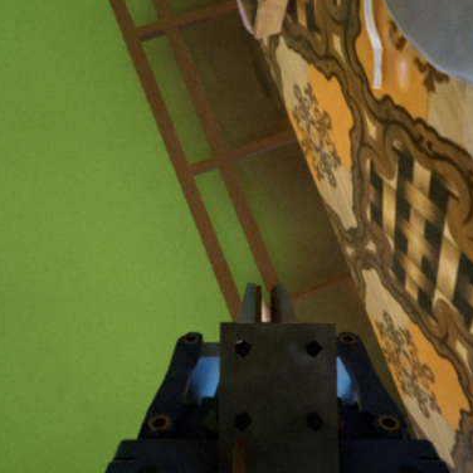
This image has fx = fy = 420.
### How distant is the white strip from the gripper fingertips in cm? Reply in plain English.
Approximately 25.8 cm.

